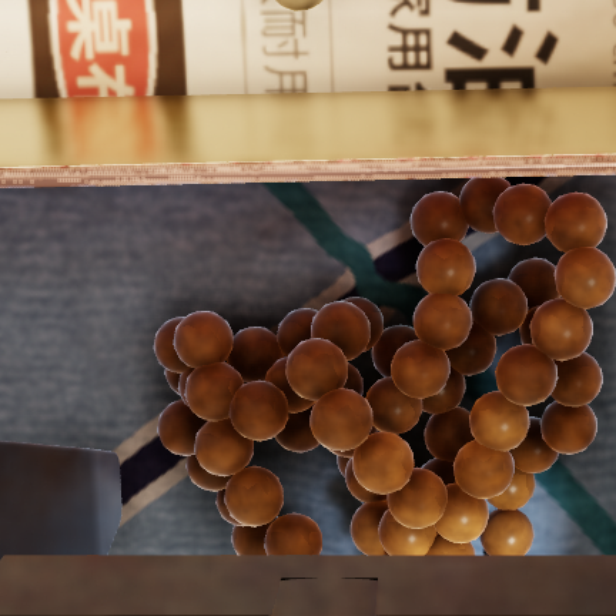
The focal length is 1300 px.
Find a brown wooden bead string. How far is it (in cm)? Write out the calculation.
Location: (455, 489)
Edges: (162, 365), (598, 365)
Apparent span = 598 − 162 = 436 px
True span ≈ 6.1 cm
Distance = focal length × true span / apparent span = 1300 × 6.1 / 436 = 18.2 cm
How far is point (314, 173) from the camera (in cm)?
13.7
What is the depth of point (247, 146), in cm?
14.8
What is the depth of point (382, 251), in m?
0.190
